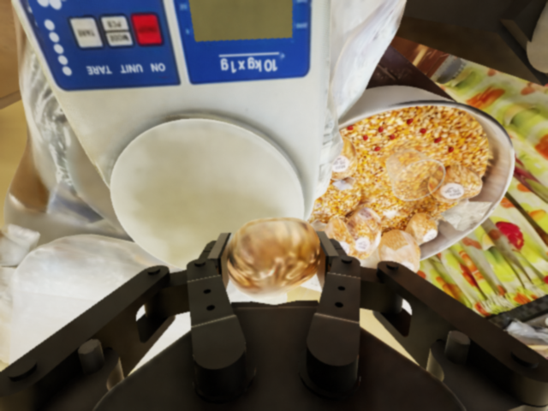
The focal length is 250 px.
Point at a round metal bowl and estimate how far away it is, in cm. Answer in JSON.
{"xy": [389, 101], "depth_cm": 31.5}
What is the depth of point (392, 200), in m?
0.494
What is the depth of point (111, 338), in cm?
7.8
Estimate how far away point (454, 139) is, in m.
0.372
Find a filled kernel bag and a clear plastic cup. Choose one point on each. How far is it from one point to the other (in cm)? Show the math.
Filled kernel bag: pixel (271, 247), depth ≈ 11.7 cm
Clear plastic cup: pixel (405, 189), depth ≈ 41.6 cm
Gap in the image plane ≈ 22.7 cm
Depth gap = 41.6 − 11.7 = 29.9 cm
Total distance = √(gap in the image plane² + depth gap²) = √(22.7² + 29.9²) = 37.5 cm
